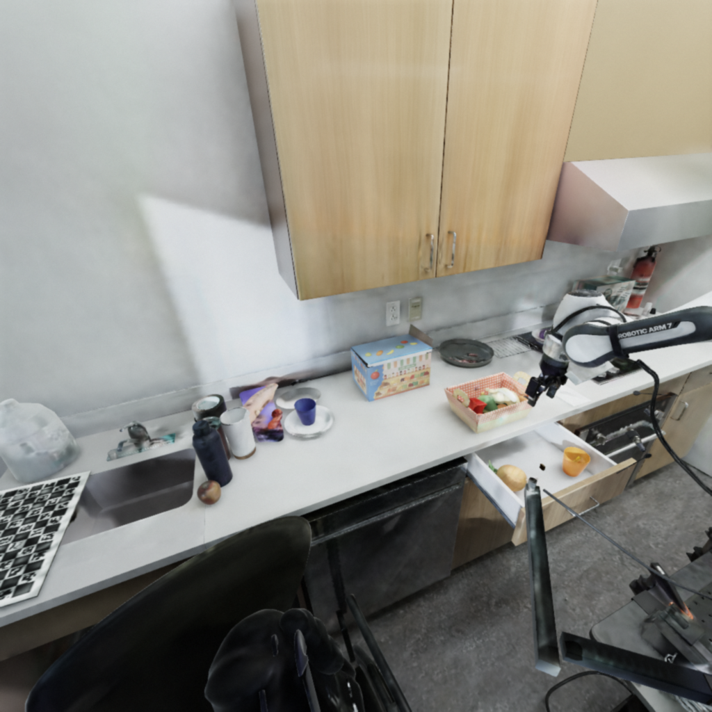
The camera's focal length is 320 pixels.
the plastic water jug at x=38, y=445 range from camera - 101.4 centimeters
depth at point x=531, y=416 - 117.1 centimeters
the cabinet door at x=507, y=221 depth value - 105.5 centimeters
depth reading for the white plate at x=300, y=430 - 117.6 centimeters
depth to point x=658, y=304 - 194.7 centimeters
